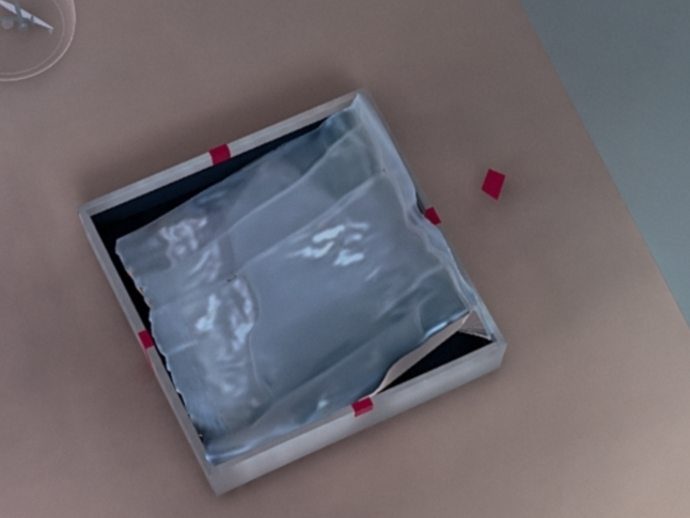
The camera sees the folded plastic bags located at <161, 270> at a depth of 80.8 centimetres.
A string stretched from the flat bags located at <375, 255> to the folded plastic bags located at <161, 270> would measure 11.9 centimetres.
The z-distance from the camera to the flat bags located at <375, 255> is 80.6 centimetres.
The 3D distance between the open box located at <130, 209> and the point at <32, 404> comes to 12.1 centimetres.
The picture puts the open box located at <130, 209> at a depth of 82.0 centimetres.
